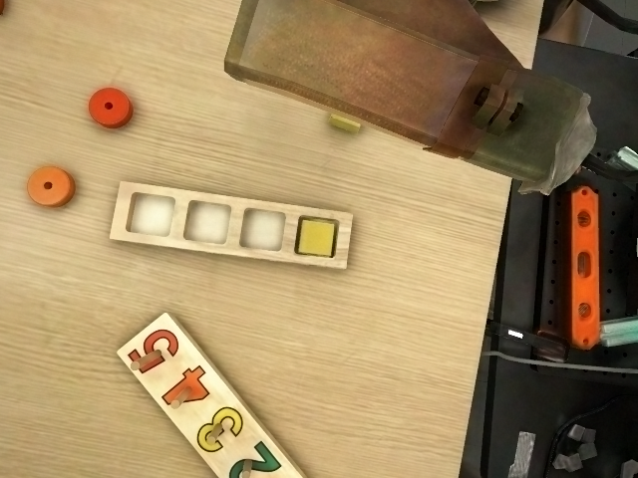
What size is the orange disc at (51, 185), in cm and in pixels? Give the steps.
Physical size ~ 3.8 cm
Edge pixels: (51, 166), (51, 208)
Size in pixels = 208 - 166 = 42 px
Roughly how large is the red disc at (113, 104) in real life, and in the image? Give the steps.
Physical size ~ 3.8 cm
Edge pixels: (96, 122), (125, 93)
Size in pixels = sqrt((125 - 96)**2 + (122 - 93)**2) = 41 px
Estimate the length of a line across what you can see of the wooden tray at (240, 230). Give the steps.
Physical size ~ 21.4 cm
Edge pixels: (114, 210), (349, 241)
Size in pixels = sqrt((349 - 114)**2 + (241 - 210)**2) = 237 px
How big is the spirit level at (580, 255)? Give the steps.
Physical size ~ 19.9 cm
Edge pixels: (580, 186), (580, 349)
Size in pixels = 349 - 186 = 163 px
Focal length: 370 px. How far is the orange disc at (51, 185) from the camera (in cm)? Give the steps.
Depth = focal length * physical size / size in pixels = 370 * 3.8 / 42 = 33.5 cm
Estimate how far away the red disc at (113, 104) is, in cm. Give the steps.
Depth = focal length * physical size / size in pixels = 370 * 3.8 / 41 = 34.3 cm
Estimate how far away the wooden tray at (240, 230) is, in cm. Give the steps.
Depth = focal length * physical size / size in pixels = 370 * 21.4 / 237 = 33.4 cm
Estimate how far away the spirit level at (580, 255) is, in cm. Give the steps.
Depth = focal length * physical size / size in pixels = 370 * 19.9 / 163 = 45.2 cm
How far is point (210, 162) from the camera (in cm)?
36.1
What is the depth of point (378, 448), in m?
0.35
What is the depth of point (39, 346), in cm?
33.0
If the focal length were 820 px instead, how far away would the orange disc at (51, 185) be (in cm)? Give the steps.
Depth = focal length * physical size / size in pixels = 820 * 3.8 / 42 = 74.2 cm
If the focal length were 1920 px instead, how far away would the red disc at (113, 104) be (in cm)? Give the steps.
Depth = focal length * physical size / size in pixels = 1920 * 3.8 / 41 = 178.0 cm
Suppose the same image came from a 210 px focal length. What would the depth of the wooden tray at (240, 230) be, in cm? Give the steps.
Depth = focal length * physical size / size in pixels = 210 * 21.4 / 237 = 19.0 cm
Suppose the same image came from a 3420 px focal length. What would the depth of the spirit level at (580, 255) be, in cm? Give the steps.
Depth = focal length * physical size / size in pixels = 3420 * 19.9 / 163 = 417.5 cm
